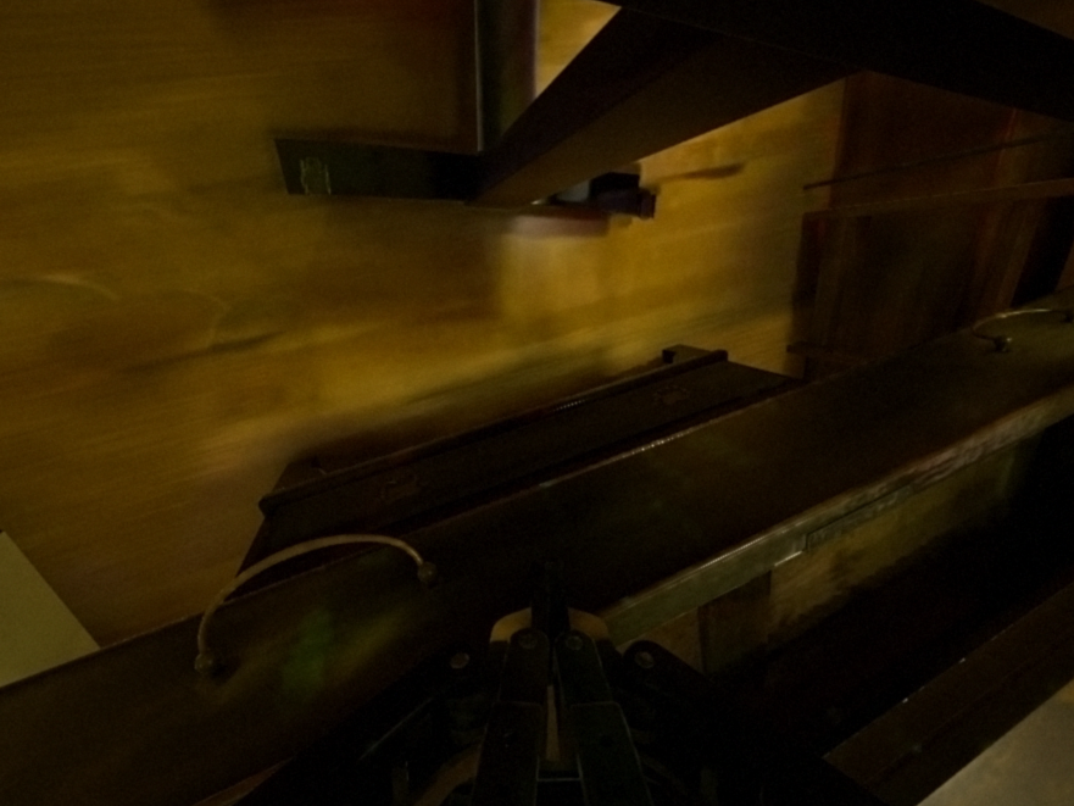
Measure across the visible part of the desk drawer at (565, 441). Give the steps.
Actual size ≈ 96.2 cm
Edge pixels: (262, 542), (770, 373)
Apparent size = √((770 − 262)² + (542 − 373)²) = 535 px
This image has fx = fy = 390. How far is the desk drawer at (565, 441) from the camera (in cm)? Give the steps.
Depth = focal length × actual size ÷ apparent size = 390 × 96.2 ÷ 535 = 70.1 cm
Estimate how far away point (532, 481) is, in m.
0.604
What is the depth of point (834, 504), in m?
0.180
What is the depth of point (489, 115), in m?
0.700
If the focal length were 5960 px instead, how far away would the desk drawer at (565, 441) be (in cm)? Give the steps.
Depth = focal length × actual size ÷ apparent size = 5960 × 96.2 ÷ 535 = 1071.7 cm
